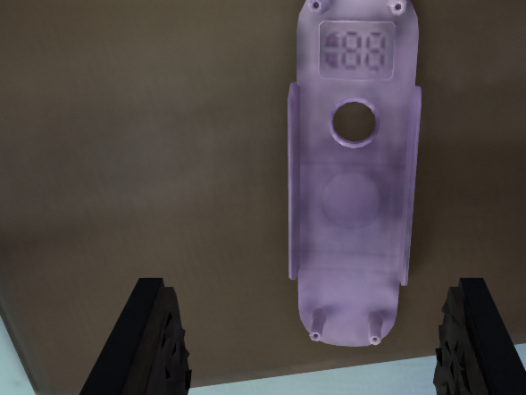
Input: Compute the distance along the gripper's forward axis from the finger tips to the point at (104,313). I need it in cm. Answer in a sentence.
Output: In the gripper's forward direction, the gap from the tips to the point at (104,313) measures 5.0 cm.
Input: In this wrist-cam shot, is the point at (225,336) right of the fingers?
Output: no
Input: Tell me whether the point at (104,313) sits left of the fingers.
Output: yes
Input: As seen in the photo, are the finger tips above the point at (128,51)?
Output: No.
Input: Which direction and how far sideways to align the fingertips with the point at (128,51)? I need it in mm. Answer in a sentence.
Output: The TCP must translate sideways to align with the point at (128,51), by 46 mm to the left.
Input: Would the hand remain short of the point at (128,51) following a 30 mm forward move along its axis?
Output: yes
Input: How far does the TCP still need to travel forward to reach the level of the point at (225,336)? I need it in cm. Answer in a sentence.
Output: The axial distance from the jaws to the point at (225,336) is 4.6 cm.
